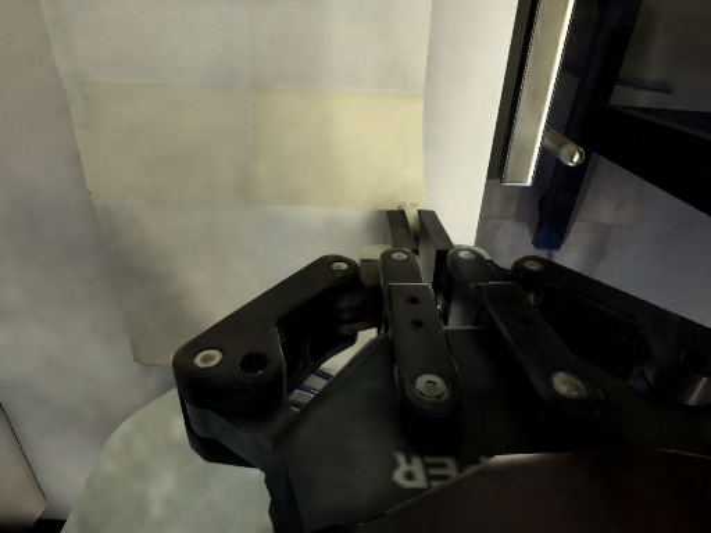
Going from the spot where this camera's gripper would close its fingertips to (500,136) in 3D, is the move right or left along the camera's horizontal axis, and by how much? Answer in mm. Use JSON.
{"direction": "right", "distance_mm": 69}

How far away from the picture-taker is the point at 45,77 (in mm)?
203

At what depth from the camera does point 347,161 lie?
17.1cm

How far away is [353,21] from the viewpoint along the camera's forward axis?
0.156 meters

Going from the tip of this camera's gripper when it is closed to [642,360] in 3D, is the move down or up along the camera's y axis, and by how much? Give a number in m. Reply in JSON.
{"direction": "down", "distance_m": 0.036}

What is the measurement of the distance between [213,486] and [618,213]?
4.099ft

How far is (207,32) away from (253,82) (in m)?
0.023

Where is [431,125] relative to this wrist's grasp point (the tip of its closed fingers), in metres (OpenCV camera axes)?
(0.016, -0.056, 0.035)

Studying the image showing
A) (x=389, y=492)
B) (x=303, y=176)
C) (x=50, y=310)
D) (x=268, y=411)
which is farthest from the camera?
(x=50, y=310)

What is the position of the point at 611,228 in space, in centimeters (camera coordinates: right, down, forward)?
(70.5, -10.5, 115.6)

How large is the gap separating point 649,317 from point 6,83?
0.282 metres

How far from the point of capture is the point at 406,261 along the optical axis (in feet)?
0.406

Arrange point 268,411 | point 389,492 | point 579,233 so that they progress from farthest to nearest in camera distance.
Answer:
point 579,233 > point 268,411 > point 389,492

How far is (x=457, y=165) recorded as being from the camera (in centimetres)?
21.7

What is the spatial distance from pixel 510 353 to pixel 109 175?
0.552ft

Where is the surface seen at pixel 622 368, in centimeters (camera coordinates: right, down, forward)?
(7.3, 2.8, 11.5)

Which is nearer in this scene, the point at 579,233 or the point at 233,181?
the point at 233,181

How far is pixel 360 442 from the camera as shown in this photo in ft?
0.238

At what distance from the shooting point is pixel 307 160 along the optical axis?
0.172 metres

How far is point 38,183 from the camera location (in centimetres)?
23.0

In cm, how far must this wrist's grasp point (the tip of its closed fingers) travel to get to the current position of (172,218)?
10.1

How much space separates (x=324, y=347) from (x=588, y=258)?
1.276 m

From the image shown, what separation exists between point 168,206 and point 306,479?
145 millimetres

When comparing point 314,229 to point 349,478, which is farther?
point 314,229

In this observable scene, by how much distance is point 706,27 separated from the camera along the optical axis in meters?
0.916

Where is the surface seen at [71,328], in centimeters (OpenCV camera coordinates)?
(-19.0, 4.1, 28.0)
